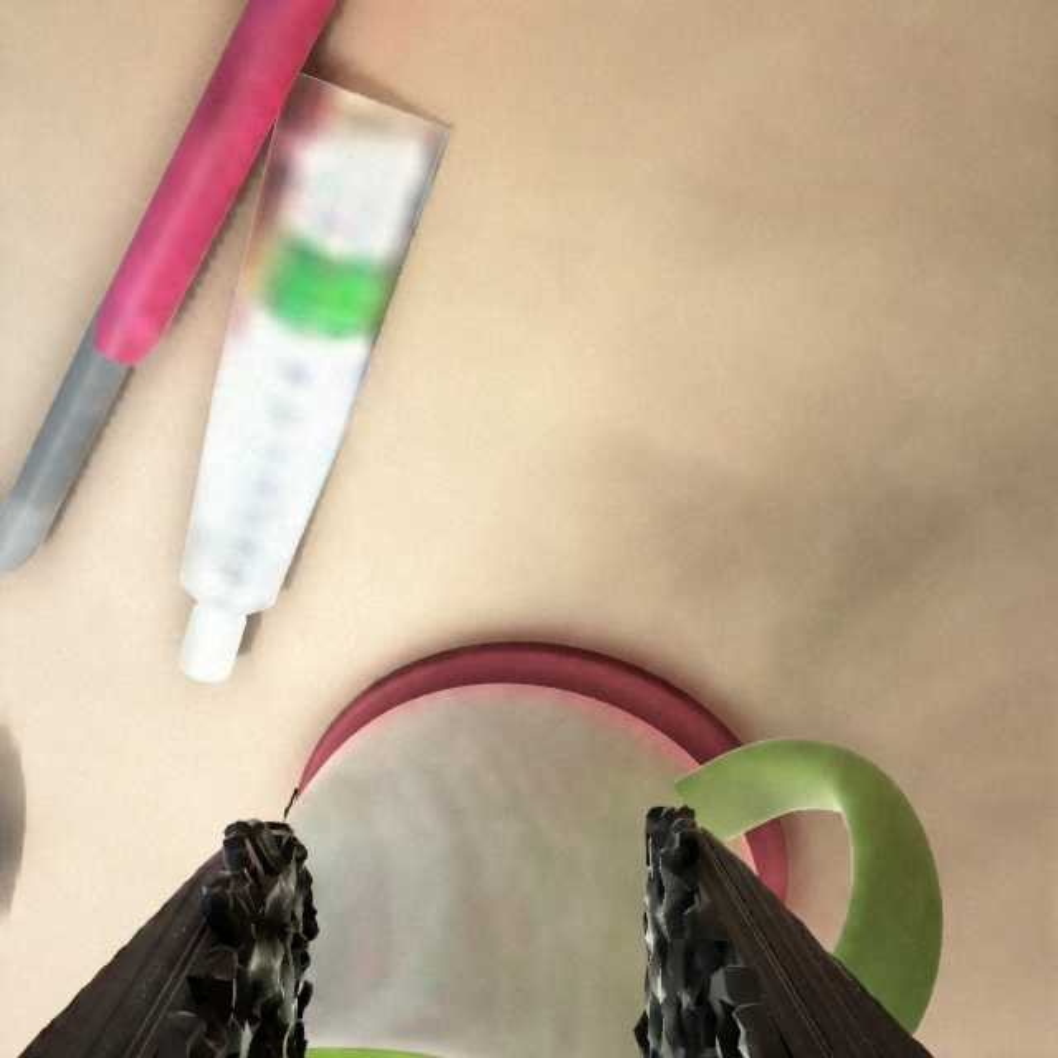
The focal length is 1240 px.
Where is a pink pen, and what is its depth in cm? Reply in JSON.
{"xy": [162, 235], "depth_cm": 17.9}
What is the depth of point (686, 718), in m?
0.206
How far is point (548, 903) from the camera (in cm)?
15.3
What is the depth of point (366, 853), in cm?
16.3
